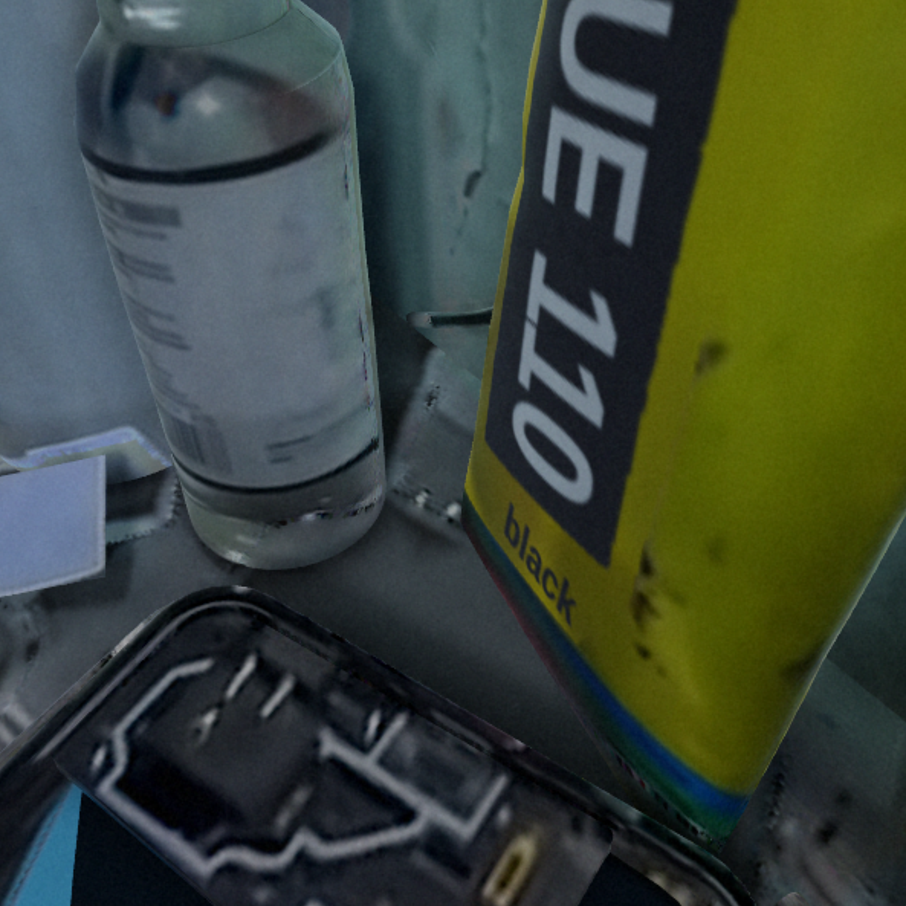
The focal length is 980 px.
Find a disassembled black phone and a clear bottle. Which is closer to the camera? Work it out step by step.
Disassembled black phone: at (390, 877), depth: about 9.9 cm
Clear bottle: at (231, 355), depth: about 12.4 cm
Depths: 9.9 < 12.4
Answer: disassembled black phone
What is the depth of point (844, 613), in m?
0.079
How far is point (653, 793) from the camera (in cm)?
10.6
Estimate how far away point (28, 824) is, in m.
0.107
